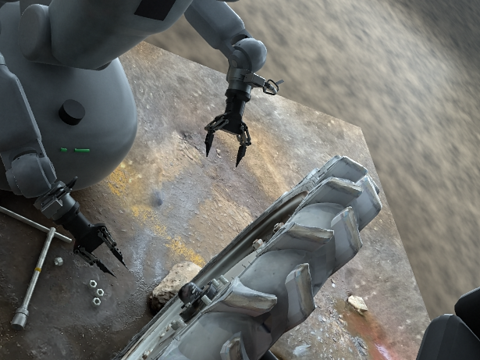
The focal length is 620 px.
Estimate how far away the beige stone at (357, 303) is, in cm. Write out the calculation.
Actual span ≈ 9.5 cm
Endpoints: (348, 296), (366, 311)
Span in pixels = √((366 − 348)² + (311 − 296)²) = 23 px
Depth = focal length × actual span / span in pixels = 620 × 9.5 / 23 = 256.1 cm
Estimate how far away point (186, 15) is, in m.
1.71
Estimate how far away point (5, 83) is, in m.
1.33
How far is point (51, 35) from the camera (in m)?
1.49
